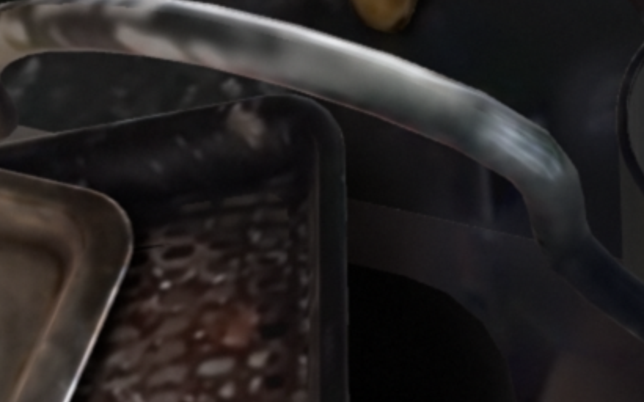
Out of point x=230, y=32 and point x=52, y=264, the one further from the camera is point x=52, y=264.
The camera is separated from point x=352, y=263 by 44.1 centimeters.
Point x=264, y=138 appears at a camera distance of 43.8 centimeters.
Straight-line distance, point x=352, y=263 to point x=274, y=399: 6.0 centimeters.
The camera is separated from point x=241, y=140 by 44.1 centimeters.
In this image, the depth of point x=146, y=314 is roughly 43.6 centimeters.
